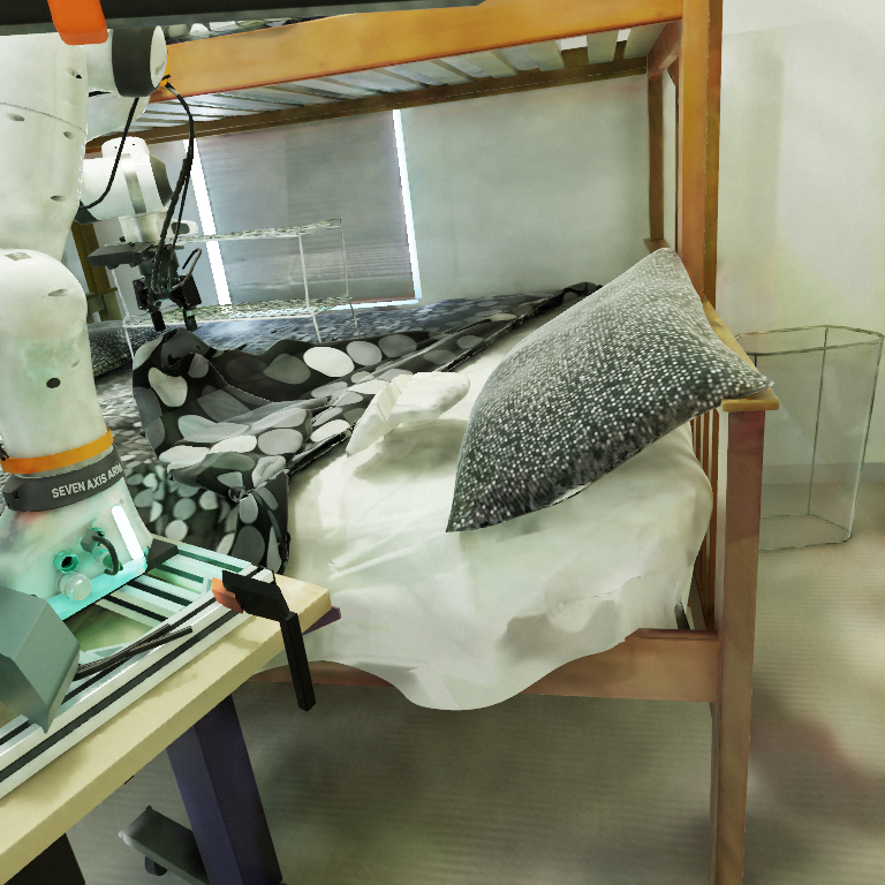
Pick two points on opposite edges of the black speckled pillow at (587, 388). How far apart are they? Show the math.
Actual size ≈ 40.7 cm
Opposite edges: (457, 462), (707, 321)
Size in pixels = √((707 - 457)² + (462 - 321)²) = 287 px
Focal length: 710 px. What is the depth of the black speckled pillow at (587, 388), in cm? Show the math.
Distance from the camera = focal length × actual size / size in pixels = 710 × 40.7 / 287 = 100.7 cm
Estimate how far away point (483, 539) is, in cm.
105.5
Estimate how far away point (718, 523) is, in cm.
98.8
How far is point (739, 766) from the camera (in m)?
1.066
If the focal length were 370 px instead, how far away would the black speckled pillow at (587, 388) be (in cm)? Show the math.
Distance from the camera = focal length × actual size / size in pixels = 370 × 40.7 / 287 = 52.5 cm
